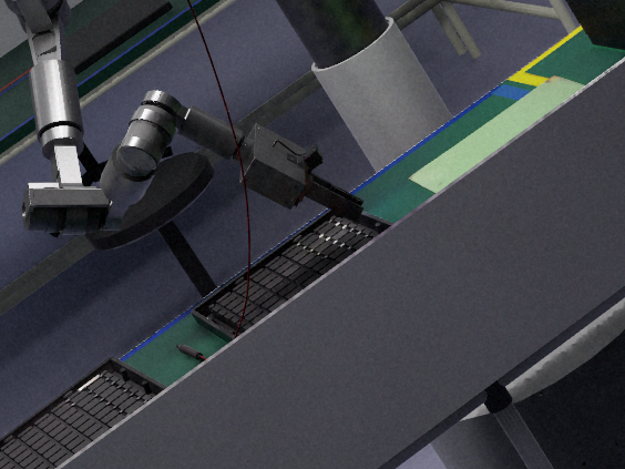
Say the depth of the surface at x=20, y=447.
(A) 2.4 ft (B) 7.0 ft (C) 4.1 ft (D) 11.9 ft
(D)
How much is the distance from the surface at x=624, y=408 to the surface at x=20, y=447?
(A) 2.4 ft (B) 3.5 ft
(B)
Is the surface at x=386, y=91 nearer than 30 ft to the camera or not?
(A) Yes (B) No
(A)
What depth does the camera see the surface at x=624, y=408 at?
(A) 13.6 ft (B) 20.9 ft
(A)
distance from the surface at x=224, y=305 to the surface at x=62, y=131?
(A) 0.7 ft (B) 2.3 ft (C) 1.3 ft (D) 0.4 ft
(C)
What is the depth value of the surface at x=329, y=226?
(A) 12.4 ft (B) 25.1 ft
(A)
i need the depth for the surface at x=224, y=305
(A) 12.3 ft (B) 4.1 ft (C) 7.1 ft (D) 21.3 ft
(A)
